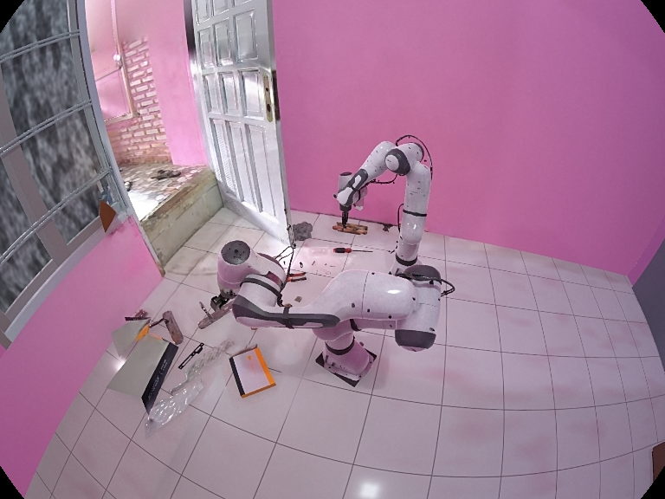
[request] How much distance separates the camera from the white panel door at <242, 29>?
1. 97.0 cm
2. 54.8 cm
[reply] 1
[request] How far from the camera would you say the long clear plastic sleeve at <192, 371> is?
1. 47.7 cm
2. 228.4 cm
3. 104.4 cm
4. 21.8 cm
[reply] 3
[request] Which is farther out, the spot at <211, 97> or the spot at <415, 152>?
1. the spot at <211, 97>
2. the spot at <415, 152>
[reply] 1
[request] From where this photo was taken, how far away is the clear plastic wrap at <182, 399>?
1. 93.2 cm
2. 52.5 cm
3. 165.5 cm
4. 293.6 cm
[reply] 1
